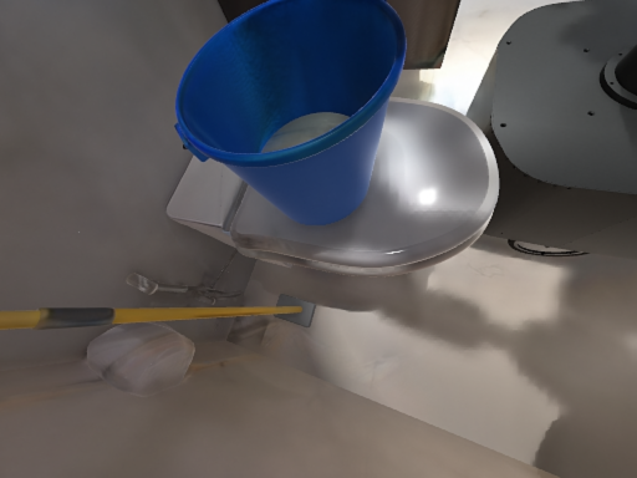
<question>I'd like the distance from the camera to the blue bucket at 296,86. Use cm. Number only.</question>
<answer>38.6</answer>
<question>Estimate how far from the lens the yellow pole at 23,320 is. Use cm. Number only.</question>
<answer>24.5</answer>
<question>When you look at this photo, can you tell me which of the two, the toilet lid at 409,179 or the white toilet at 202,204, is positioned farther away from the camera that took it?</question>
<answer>white toilet</answer>
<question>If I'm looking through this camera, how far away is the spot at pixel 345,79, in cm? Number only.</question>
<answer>35.3</answer>
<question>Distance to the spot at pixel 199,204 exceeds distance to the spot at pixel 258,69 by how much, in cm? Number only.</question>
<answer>17.1</answer>
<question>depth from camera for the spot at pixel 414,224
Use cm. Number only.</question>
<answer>39.5</answer>
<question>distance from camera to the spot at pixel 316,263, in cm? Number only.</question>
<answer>45.5</answer>
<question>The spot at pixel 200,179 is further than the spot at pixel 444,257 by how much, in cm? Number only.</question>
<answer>13.6</answer>
